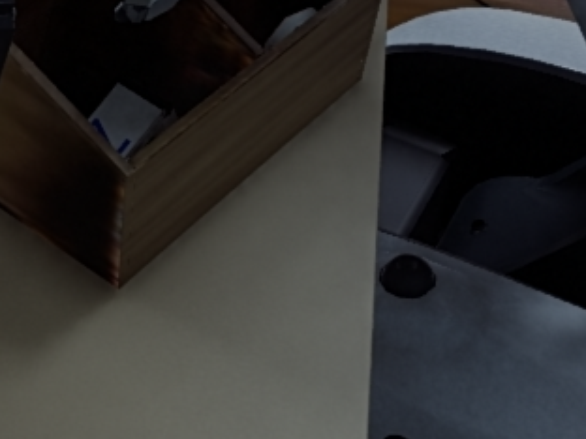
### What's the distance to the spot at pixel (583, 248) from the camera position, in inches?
Approx. 45.4 inches.

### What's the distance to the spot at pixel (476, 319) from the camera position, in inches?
Approx. 42.1 inches.

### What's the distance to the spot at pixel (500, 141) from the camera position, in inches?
Approx. 54.6 inches.

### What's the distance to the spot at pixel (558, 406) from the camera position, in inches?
Approx. 41.1 inches.

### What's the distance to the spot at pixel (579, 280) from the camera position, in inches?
Approx. 46.4 inches.

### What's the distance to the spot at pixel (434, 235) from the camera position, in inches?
Approx. 57.6 inches.

